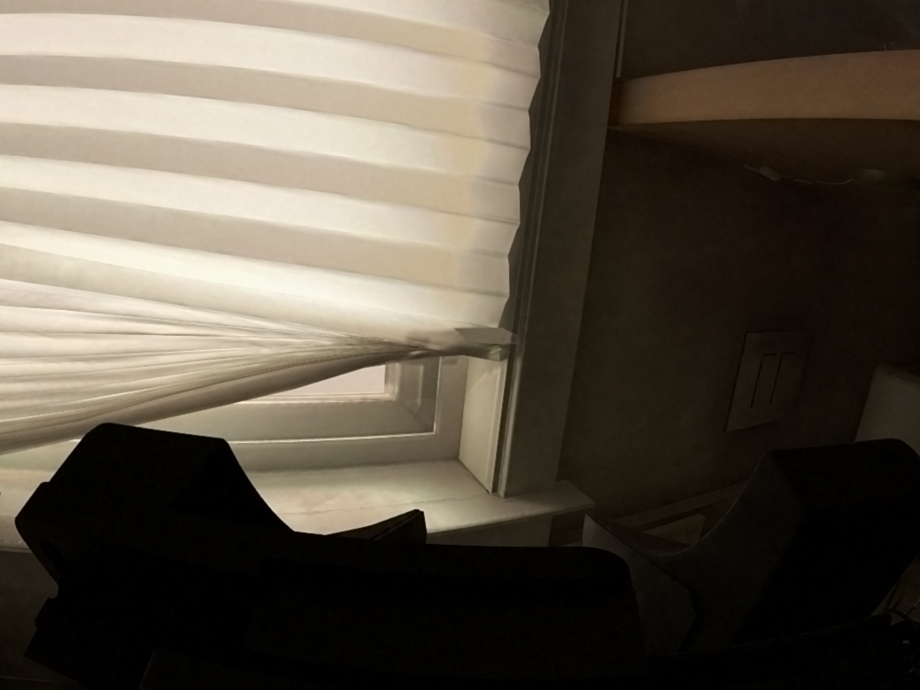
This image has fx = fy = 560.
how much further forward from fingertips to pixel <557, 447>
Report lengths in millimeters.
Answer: Pixel <557, 447>: 252 mm.
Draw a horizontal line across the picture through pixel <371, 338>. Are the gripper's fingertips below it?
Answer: Yes.
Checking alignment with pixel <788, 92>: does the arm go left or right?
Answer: Right, as far as I can tell.
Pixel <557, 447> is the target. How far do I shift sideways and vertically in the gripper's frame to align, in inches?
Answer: You'd move 1.5 in right and 8.0 in down.
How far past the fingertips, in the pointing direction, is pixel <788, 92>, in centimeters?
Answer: Estimated 20.4 cm.
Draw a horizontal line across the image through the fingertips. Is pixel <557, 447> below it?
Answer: No.
